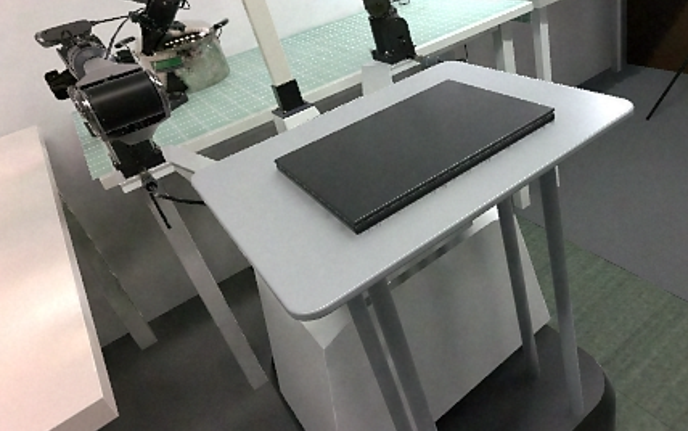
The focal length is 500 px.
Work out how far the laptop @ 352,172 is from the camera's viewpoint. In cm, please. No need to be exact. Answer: 63 centimetres.
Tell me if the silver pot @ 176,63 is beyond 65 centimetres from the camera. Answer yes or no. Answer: Yes.
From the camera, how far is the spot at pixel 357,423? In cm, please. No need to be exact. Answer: 90 centimetres.
